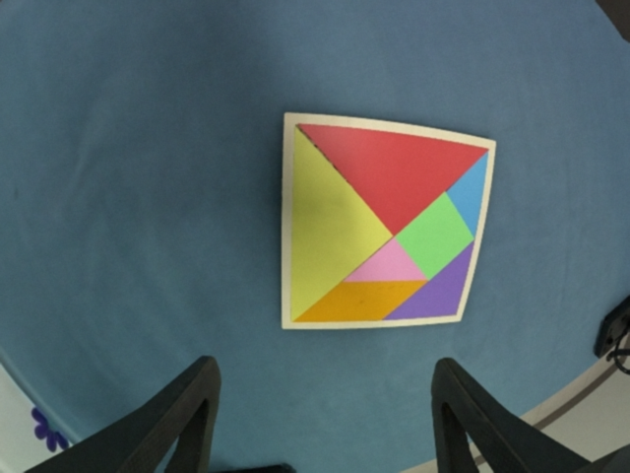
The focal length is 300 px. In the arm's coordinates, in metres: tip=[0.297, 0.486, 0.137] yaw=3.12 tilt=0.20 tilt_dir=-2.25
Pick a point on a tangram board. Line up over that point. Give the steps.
Tangram board: at (289, 141)
Going straight down, the gripper lands at: (308, 268)
Gap right in the picture ≈ -0.011 m
Gap up in the picture ≈ 0.073 m
Picture right, in the arm's axes = (cos(yaw), sin(yaw)) = (cos(3.12), sin(3.12)) = (-1.000, 0.022)
Picture up, in the arm's axes = (-sin(yaw), cos(yaw)) = (-0.022, -1.000)
Move = gap right · picture right + gap up · picture up = -0.011 · (-1.000, 0.022) + 0.073 · (-0.022, -1.000) = (0.009, -0.073) m
Target = tip + move = (0.297, 0.486) + (0.009, -0.073) = (0.306, 0.413) m
Distance to move = √(0.009² + (-0.073)²) = 0.074 m
Lined up to begin with (within 0.02 m)? 0.074 ≥ 0.02, so no
